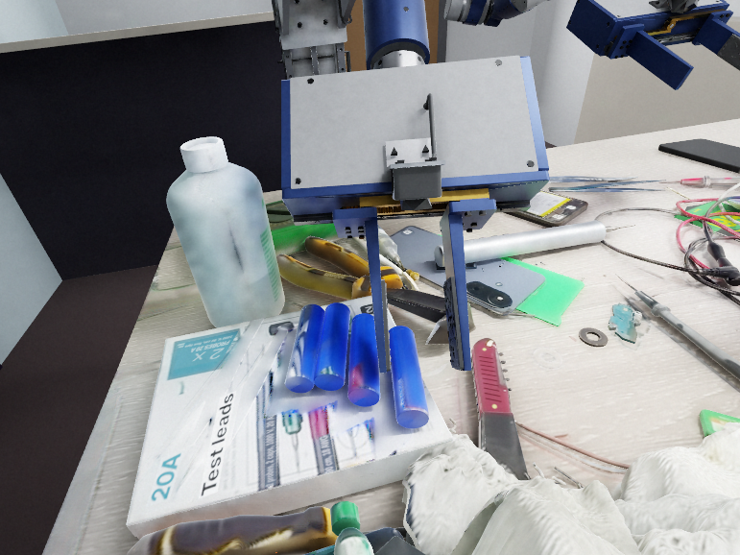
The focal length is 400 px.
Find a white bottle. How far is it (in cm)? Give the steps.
Position in the image: (226, 249)
Endpoints: (184, 252), (271, 234)
Size in pixels = sqrt((271 - 184)**2 + (252 - 234)**2) = 89 px
Actual size ~ 6.8 cm
Depth = focal length * actual size / size in pixels = 400 * 6.8 / 89 = 30.6 cm
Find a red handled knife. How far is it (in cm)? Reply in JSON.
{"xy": [495, 390], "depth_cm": 25.1}
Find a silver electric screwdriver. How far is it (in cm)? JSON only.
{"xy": [535, 237], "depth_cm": 38.1}
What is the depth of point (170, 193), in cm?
28.4
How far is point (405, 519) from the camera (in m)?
0.182
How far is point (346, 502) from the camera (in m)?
0.175
